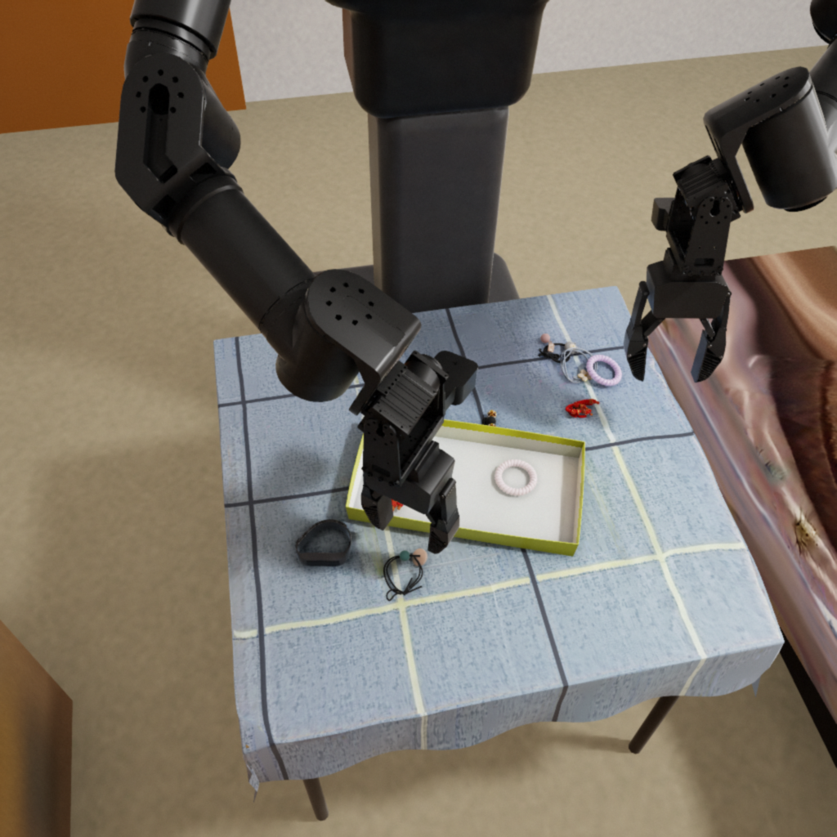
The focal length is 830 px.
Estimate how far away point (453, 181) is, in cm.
115.8
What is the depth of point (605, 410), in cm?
116.0
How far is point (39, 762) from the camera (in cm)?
122.0
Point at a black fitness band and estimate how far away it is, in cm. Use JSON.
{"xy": [334, 558], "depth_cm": 99.2}
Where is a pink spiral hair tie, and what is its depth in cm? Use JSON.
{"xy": [498, 478], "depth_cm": 107.4}
